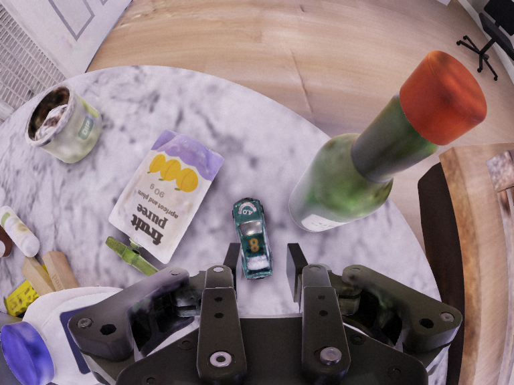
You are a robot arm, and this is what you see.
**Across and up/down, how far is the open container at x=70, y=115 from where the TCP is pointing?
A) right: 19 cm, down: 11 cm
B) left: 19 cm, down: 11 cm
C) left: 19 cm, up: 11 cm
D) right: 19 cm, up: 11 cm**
C

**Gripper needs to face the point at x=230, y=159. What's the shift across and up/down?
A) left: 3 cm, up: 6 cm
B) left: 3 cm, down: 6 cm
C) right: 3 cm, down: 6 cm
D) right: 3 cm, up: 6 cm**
A

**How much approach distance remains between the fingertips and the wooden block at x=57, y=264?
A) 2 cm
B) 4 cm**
A

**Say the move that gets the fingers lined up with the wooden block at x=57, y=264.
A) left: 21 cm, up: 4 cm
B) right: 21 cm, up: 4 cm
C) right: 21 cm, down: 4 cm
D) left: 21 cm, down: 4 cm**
D

